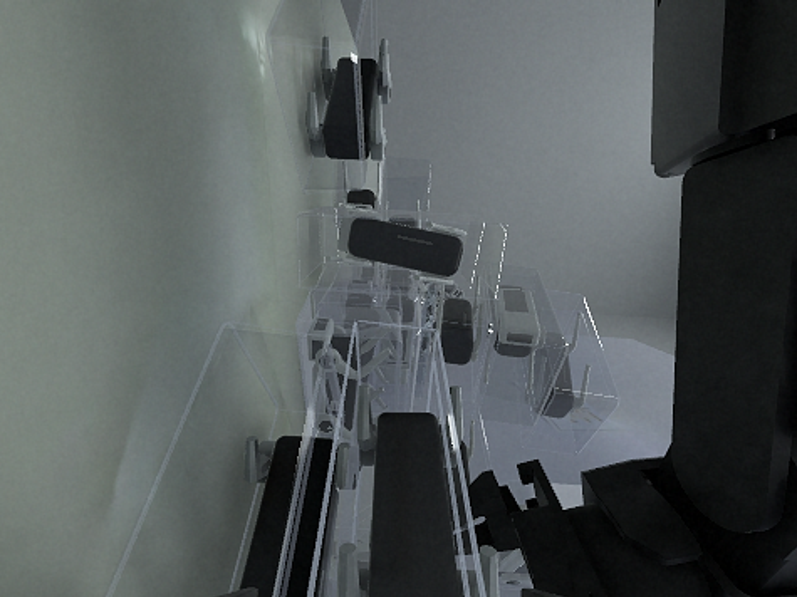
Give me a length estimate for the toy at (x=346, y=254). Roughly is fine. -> 16 cm
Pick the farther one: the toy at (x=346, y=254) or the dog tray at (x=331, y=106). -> the toy
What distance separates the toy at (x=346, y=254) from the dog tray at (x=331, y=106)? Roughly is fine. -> 10 cm
